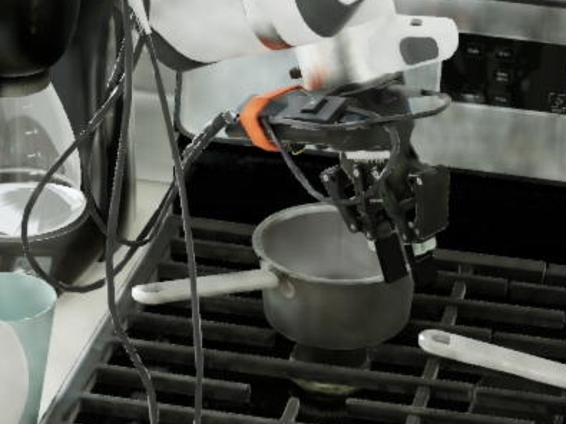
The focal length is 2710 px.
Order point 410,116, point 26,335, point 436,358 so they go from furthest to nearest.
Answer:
point 436,358, point 26,335, point 410,116

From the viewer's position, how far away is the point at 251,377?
246.9 centimetres

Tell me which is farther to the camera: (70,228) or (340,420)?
(70,228)

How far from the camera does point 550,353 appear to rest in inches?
94.81

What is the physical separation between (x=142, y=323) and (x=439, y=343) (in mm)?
354

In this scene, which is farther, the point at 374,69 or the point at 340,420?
the point at 340,420

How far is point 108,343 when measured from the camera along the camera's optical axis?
2377 millimetres

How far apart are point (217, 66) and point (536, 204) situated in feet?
1.077

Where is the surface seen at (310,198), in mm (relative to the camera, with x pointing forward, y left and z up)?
(2605, -26, 13)

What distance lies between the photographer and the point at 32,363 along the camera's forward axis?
224.6 centimetres

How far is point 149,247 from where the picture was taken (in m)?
2.546

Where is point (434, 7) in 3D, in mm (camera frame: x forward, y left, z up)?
(2499, -140, 189)

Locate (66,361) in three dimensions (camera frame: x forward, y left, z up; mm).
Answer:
(2421, 193, -134)

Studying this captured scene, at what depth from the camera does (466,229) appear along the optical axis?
258.3 cm

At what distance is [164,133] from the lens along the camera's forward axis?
108.55 inches

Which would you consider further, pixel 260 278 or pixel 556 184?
pixel 556 184

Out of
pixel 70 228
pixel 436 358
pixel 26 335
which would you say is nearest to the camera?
pixel 26 335

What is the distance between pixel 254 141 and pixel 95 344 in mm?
297

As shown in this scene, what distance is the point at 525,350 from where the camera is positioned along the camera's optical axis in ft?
7.916

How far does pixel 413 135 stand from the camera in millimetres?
2534

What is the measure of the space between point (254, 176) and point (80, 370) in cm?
35.5

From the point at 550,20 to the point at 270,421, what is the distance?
1.588ft

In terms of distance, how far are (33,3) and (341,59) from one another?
1.267ft
